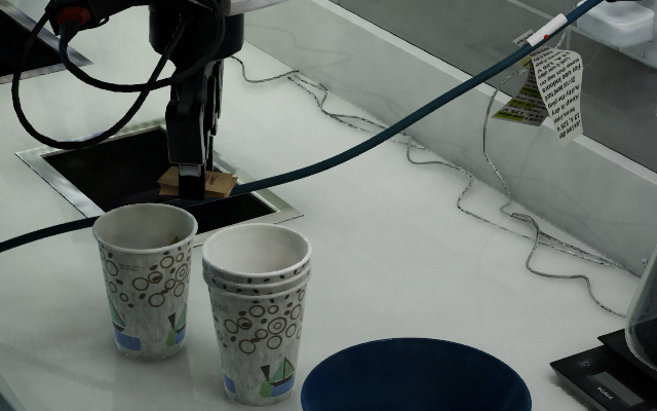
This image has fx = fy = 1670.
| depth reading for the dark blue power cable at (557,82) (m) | 1.47 |
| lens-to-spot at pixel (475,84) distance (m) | 1.44 |
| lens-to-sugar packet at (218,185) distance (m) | 1.37 |
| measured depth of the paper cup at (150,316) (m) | 1.42 |
